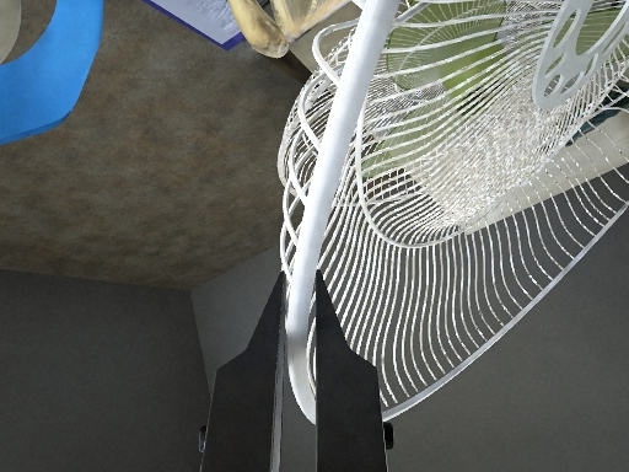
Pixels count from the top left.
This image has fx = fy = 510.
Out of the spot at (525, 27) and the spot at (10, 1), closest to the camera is the spot at (10, 1).
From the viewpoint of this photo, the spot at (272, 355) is 0.105m away.
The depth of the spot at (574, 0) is 0.199m.
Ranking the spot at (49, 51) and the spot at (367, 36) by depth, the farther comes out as the spot at (49, 51).
